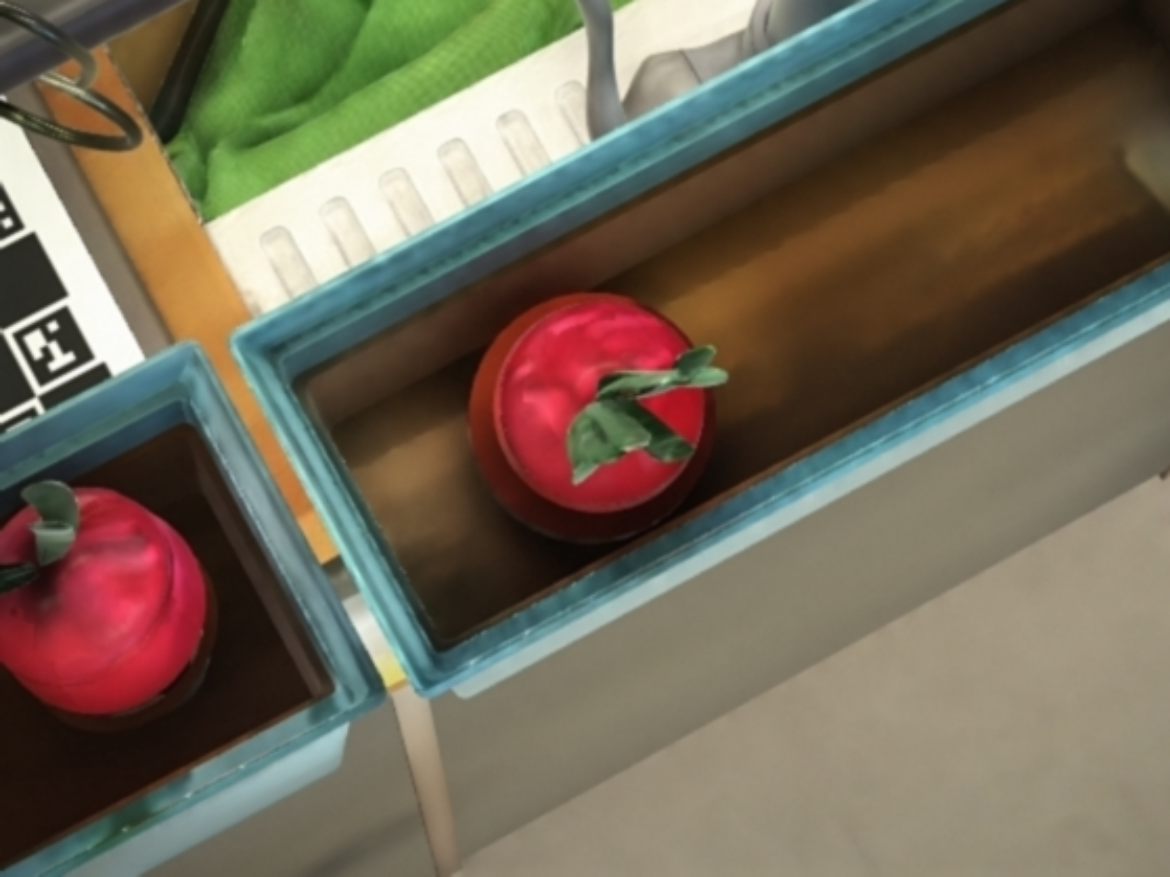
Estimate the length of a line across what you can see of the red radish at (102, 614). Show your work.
Actual span ≈ 5.2 cm
Edge pixels: (102, 488), (102, 713)
Span in pixels = 713 − 488 = 225 px
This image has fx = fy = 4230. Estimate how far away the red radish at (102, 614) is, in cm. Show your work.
Distance from the camera = focal length × actual span / span in pixels = 4230 × 5.2 / 225 = 97.8 cm
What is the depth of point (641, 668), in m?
1.450
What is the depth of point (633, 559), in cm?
98.8
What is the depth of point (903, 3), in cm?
101.6
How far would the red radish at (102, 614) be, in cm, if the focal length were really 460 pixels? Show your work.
Distance from the camera = focal length × actual span / span in pixels = 460 × 5.2 / 225 = 10.6 cm
